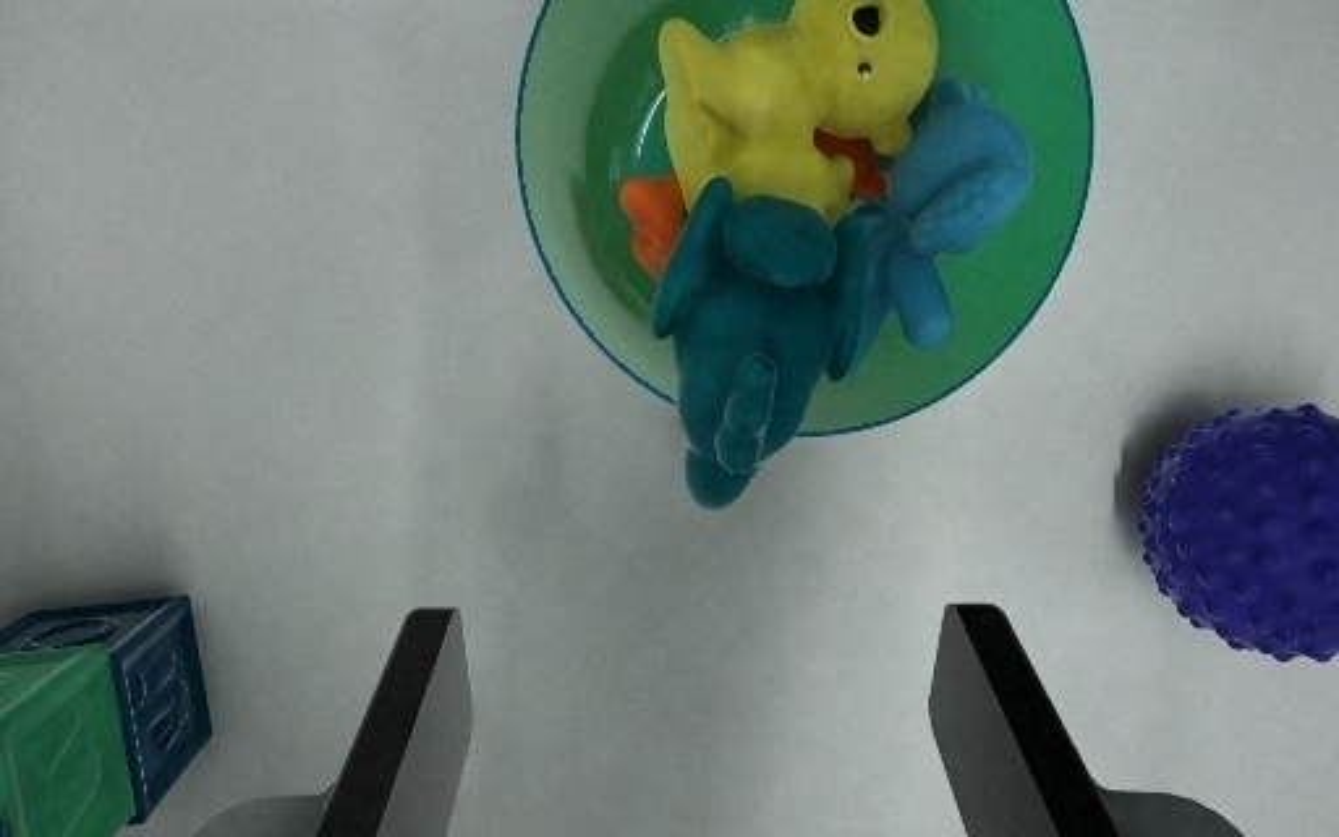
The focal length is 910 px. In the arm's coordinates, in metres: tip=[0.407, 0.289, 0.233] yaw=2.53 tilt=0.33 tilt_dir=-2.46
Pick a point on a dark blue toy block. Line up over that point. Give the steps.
Dark blue toy block: pixel (152, 686)
Spot straight below the gripper: (626, 425)
Error right in the image ≈ -0.151 m
Error up in the image ≈ -0.077 m
Image right, in the arm's axes = (cos(yaw), sin(yaw)) = (cos(2.53), sin(2.53)) = (-0.819, 0.574)
Image up, in the arm's axes = (-sin(yaw), cos(yaw)) = (-0.574, -0.819)
Move = error right · image right + error up · image up = -0.151 · (-0.819, 0.574) + (-0.077) · (-0.574, -0.819) = (0.168, -0.024) m
Target = tip + move = (0.407, 0.289) + (0.168, -0.024) = (0.575, 0.265) m
Length of the move = √(0.168² + (-0.024)²) = 0.170 m
Already lined up (within 0.02 m)? 0.170 ≥ 0.02, so no
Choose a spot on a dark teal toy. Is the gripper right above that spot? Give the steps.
Dark teal toy: pixel (772, 312)
Spot straight below the gripper: (626, 425)
Error right in the image ≈ 0.029 m
Error up in the image ≈ 0.042 m
Image right, in the arm's axes = (cos(yaw), sin(yaw)) = (cos(2.53), sin(2.53)) = (-0.819, 0.574)
Image up, in the arm's axes = (-sin(yaw), cos(yaw)) = (-0.574, -0.819)
Move = error right · image right + error up · image up = 0.029 · (-0.819, 0.574) + 0.042 · (-0.574, -0.819) = (-0.048, -0.018) m
Target = tip + move = (0.407, 0.289) + (-0.048, -0.018) = (0.359, 0.271) m
Length of the move = √((-0.048)² + (-0.018)²) = 0.051 m
Lined up (within 0.02 m)? 0.051 ≥ 0.02, so no
